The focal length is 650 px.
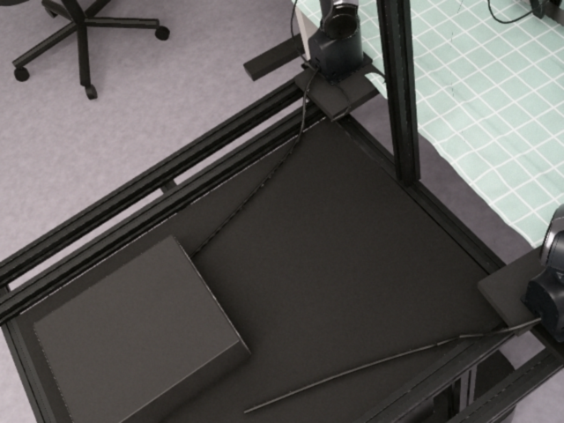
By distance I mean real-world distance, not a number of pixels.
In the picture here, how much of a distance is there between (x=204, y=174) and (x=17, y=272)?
380 mm

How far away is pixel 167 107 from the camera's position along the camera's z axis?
2342 millimetres

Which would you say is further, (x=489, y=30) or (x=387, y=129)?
(x=387, y=129)

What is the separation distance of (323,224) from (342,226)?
32 mm

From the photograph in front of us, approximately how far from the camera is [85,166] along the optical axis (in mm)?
2268

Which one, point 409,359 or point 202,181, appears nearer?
point 409,359

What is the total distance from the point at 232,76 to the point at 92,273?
1370mm

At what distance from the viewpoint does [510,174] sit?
101.4 cm

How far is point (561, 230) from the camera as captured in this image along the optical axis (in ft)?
2.489

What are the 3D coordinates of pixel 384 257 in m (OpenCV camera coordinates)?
(0.163, 0.073, 1.030)

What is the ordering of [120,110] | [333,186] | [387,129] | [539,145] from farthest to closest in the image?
[120,110]
[387,129]
[333,186]
[539,145]

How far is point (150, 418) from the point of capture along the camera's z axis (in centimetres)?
93.9

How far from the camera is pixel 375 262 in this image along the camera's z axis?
102.9cm

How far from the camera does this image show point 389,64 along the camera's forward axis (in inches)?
34.81

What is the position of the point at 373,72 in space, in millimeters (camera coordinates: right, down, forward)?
(167, -255, 1189)

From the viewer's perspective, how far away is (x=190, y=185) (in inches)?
46.04

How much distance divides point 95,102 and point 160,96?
0.861ft

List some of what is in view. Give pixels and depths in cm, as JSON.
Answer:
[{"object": "wire", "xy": [388, 358], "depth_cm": 93.4}, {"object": "box", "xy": [121, 358], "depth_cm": 95.4}]
